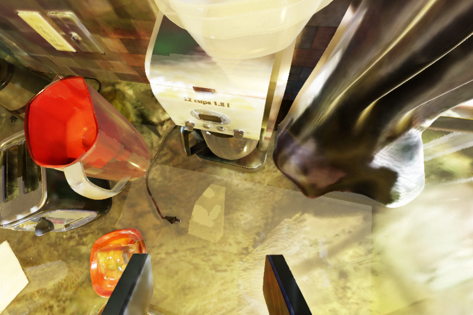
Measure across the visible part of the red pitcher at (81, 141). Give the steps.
Real size ≈ 18.7 cm
Edges: (56, 169), (115, 107)
Size in pixels = √((115 - 56)² + (169 - 107)²) = 86 px
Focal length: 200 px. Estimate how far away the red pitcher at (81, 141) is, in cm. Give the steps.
Depth = focal length · real size / size in pixels = 200 · 18.7 / 86 = 43.5 cm
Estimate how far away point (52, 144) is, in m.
0.424
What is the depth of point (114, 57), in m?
0.592
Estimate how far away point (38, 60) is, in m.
0.722
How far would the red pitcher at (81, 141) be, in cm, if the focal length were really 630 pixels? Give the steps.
Depth = focal length · real size / size in pixels = 630 · 18.7 / 86 = 137.0 cm
